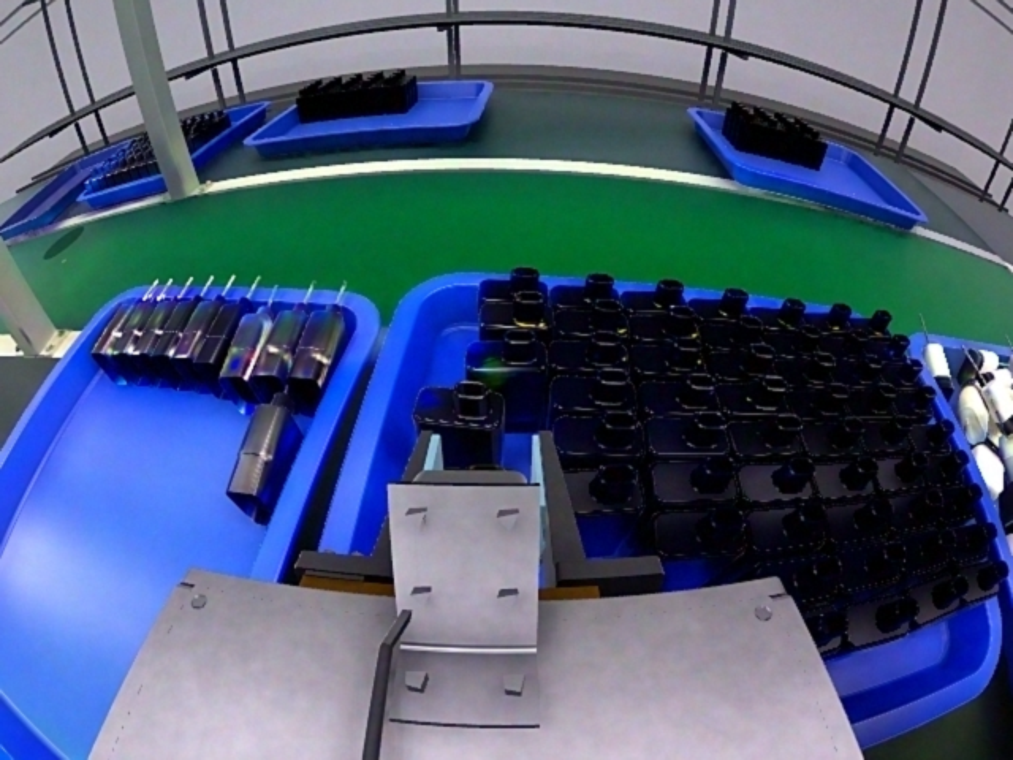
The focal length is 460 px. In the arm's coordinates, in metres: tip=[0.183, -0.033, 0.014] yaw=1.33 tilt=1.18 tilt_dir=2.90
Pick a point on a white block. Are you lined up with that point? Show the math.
White block: at (937, 358)
Where the gripper would land if lowered straight down: (488, 490)
Offset right in the image ≈ 0.373 m
Offset up in the image ≈ 0.101 m
Image right, in the arm's axes = (cos(yaw), sin(yaw)) = (cos(1.33), sin(1.33)) = (0.238, 0.971)
Image up, in the arm's axes = (-sin(yaw), cos(yaw)) = (-0.971, 0.238)
Move = offset right × image right + offset up × image up = 0.373 × (0.238, 0.971) + 0.101 × (-0.971, 0.238) = (-0.009, 0.386) m
Goal = tip + move = (0.183, -0.033) + (-0.009, 0.386) = (0.174, 0.353) m
Distance to move = √((-0.009)² + 0.386²) = 0.386 m
Lined up (within 0.02 m)? 0.386 ≥ 0.02, so no
